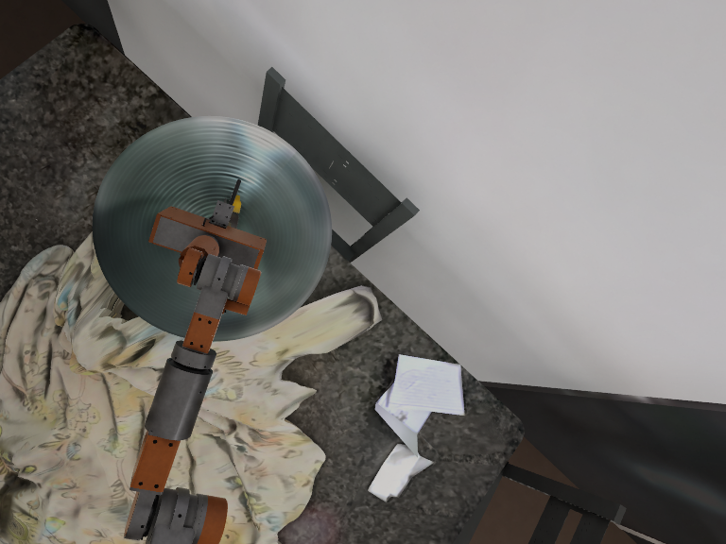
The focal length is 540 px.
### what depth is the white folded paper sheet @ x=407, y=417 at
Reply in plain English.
About 44.6 in.

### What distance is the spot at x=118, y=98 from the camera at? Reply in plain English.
Depth: 42.6 in.

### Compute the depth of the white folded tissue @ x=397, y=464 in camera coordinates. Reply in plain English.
Its depth is about 43.6 in.

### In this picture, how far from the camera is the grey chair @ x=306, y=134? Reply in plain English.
I'd estimate 44.5 in.

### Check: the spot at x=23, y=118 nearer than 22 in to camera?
No

